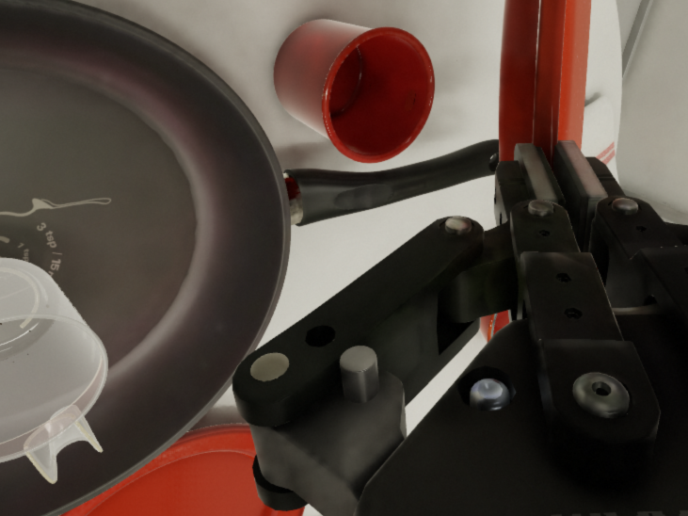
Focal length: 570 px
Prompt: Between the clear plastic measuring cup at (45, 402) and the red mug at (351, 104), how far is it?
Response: 27.7 cm

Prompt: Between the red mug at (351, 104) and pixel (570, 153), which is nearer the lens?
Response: pixel (570, 153)

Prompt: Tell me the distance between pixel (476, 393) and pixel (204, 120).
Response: 32.6 cm

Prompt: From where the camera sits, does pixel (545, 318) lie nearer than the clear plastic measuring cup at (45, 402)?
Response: yes

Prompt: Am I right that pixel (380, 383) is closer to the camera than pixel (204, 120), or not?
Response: yes

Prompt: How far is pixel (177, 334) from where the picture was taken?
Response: 45.3 cm

